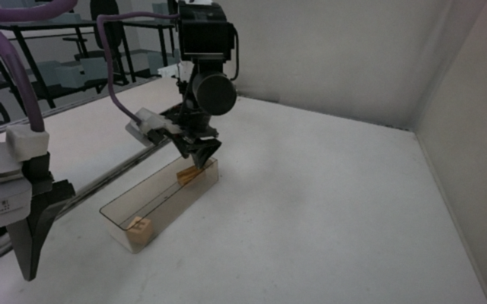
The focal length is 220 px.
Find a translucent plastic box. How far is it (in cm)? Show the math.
Pixel: (151, 197)
Opposite edges: (150, 176), (177, 217)
Apparent span = √((177 - 150)² + (217 - 176)²) = 49 px
True span ≈ 9.7 cm
Depth = focal length · true span / apparent span = 220 · 9.7 / 49 = 43.6 cm
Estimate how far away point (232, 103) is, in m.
0.31
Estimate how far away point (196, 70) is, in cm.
35.2
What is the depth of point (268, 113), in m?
0.85
